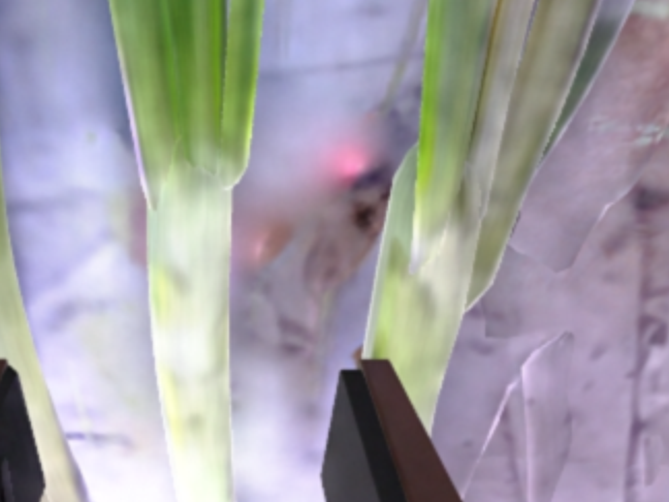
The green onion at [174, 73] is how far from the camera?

12.9 centimetres

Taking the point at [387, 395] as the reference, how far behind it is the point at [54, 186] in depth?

7.7 centimetres

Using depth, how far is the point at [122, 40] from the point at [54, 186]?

6.3 centimetres

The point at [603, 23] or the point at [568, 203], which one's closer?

The point at [603, 23]

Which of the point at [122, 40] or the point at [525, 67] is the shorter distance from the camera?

The point at [122, 40]

